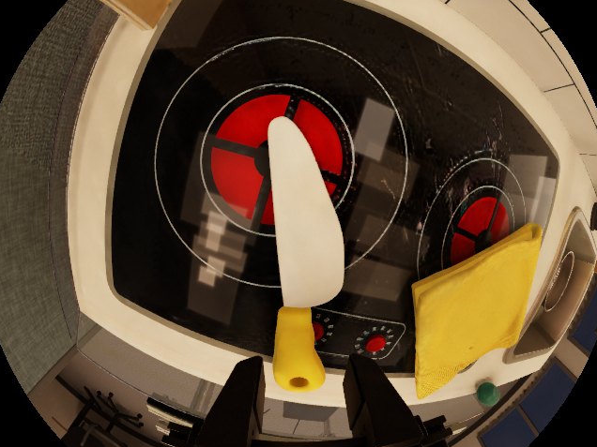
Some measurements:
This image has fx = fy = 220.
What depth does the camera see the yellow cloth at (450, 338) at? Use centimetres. Approximately 9.7 cm.
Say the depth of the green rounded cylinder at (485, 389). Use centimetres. I'd estimate 11.9 cm.
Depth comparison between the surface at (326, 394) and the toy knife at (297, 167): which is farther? I'd go with the surface at (326, 394).
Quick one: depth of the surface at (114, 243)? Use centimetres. About 8.9 cm from the camera.
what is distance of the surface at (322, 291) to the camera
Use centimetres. Estimated at 8.8 cm.
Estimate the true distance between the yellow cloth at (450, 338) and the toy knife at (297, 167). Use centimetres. They're about 12.8 cm apart.
